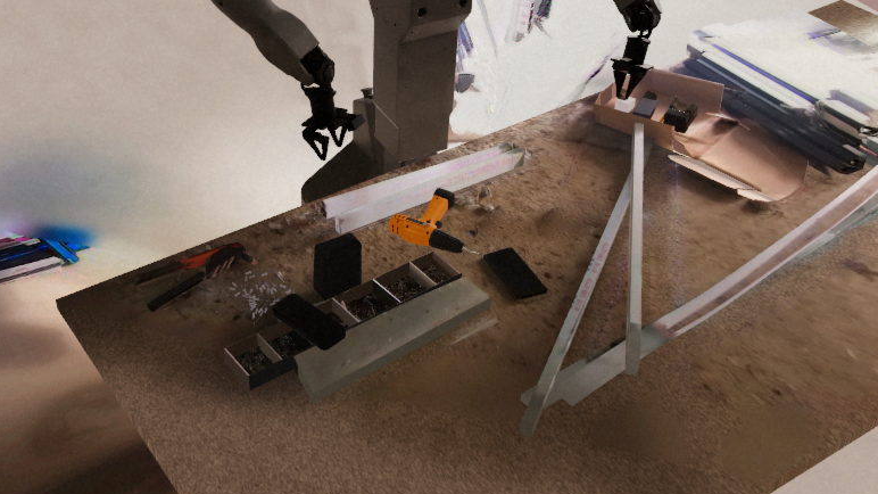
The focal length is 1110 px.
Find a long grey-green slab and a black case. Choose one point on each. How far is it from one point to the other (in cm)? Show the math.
Long grey-green slab: pixel (394, 339), depth: about 232.8 cm
Black case: pixel (323, 330), depth: about 231.8 cm
Difference in the image plane: about 14.9 cm
Depth difference = 232.8 - 231.8 = 1.0 cm
Total distance = sqrt(difference in the image plane^2 + depth difference^2) = sqrt(14.9^2 + 1.0^2) = 14.9 cm
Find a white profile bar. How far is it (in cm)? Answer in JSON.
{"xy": [366, 211], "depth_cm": 268.3}
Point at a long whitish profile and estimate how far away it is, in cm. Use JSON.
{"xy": [864, 197], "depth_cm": 263.5}
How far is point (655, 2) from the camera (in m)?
2.918
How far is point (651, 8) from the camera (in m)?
2.928
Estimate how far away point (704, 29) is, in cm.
332.1
